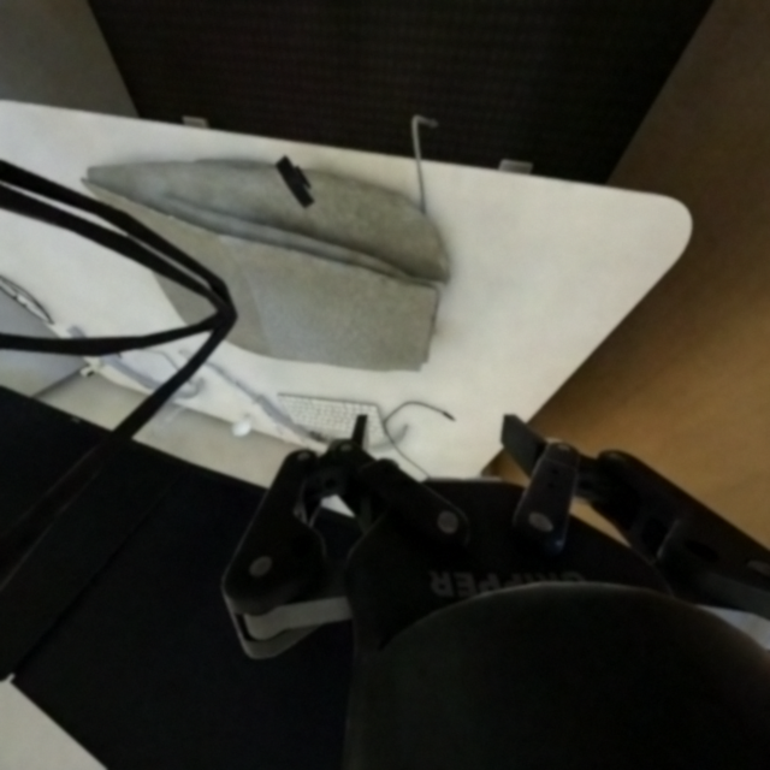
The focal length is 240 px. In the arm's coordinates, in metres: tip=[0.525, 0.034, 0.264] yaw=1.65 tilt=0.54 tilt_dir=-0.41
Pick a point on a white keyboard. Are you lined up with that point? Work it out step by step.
White keyboard: at (339, 413)
Spot straight below the gripper: (457, 293)
Offset right in the image ≈ -0.216 m
Offset up in the image ≈ -0.316 m
Image right, in the arm's axes = (cos(yaw), sin(yaw)) = (cos(1.65), sin(1.65)) = (-0.079, 0.997)
Image up, in the arm's axes = (-sin(yaw), cos(yaw)) = (-0.997, -0.079)
Move = offset right · image right + offset up · image up = -0.216 · (-0.079, 0.997) + (-0.316) · (-0.997, -0.079) = (0.332, -0.190) m
Target = tip + move = (0.525, 0.034) + (0.332, -0.190) = (0.857, -0.156) m
Distance to move = √(0.332² + (-0.190)²) = 0.383 m
Lined up (within 0.02 m)? 0.383 ≥ 0.02, so no
